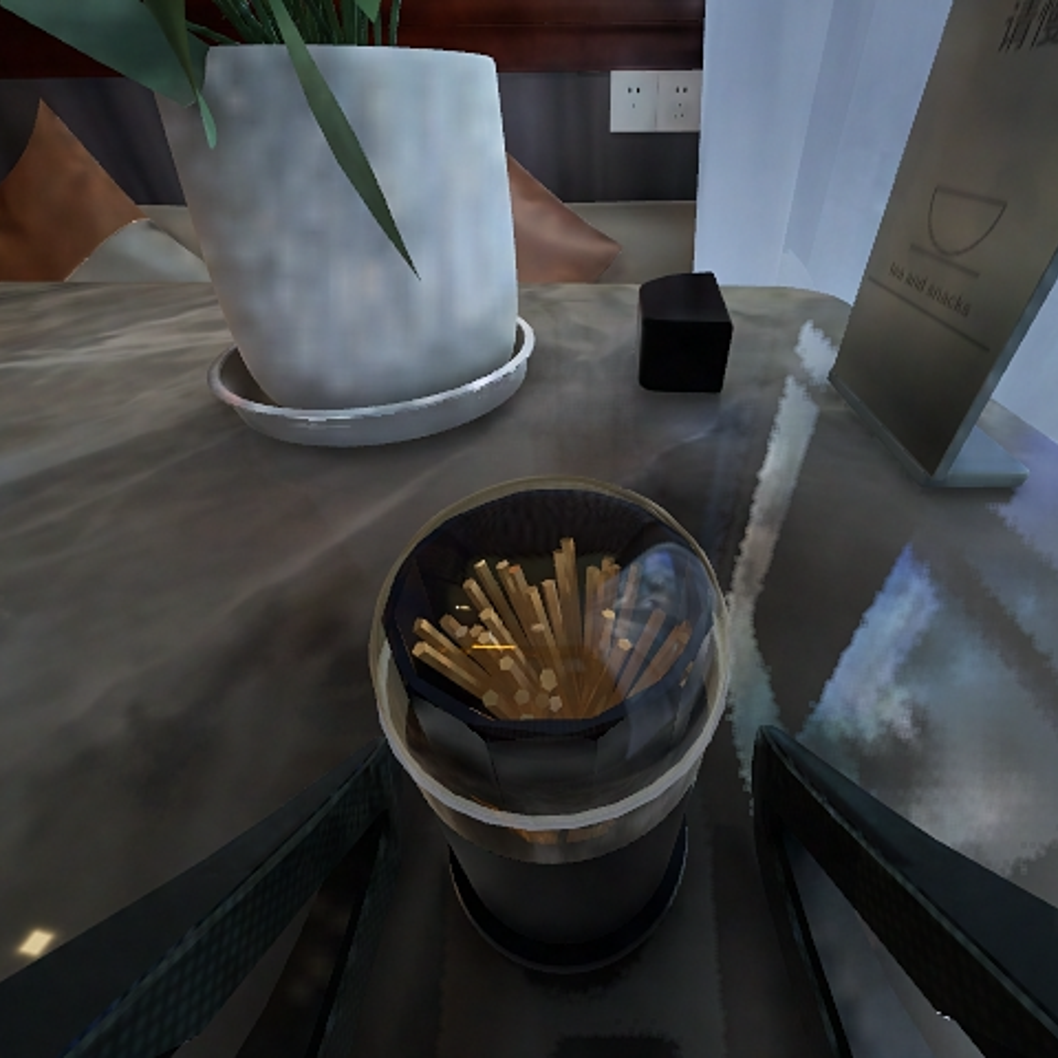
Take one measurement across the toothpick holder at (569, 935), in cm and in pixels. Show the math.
Physical size ~ 4.1 cm
Edges: (458, 895), (683, 869)
Apparent size = sqrt((683 - 458)**2 + (895 - 869)**2) = 226 px
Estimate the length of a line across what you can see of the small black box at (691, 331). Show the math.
Physical size ~ 4.7 cm
Edges: (637, 329), (731, 334)
Apparent size = sqrt((731 - 637)**2 + (334 - 329)**2) = 94 px
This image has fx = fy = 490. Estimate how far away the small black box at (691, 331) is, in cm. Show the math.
Depth = focal length * physical size / apparent size = 490 * 4.7 / 94 = 24.5 cm
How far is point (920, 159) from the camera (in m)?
0.189
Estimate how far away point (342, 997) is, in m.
0.068
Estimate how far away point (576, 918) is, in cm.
7.1
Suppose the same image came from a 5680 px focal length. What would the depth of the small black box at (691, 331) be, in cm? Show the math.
Depth = focal length * physical size / apparent size = 5680 * 4.7 / 94 = 284.0 cm
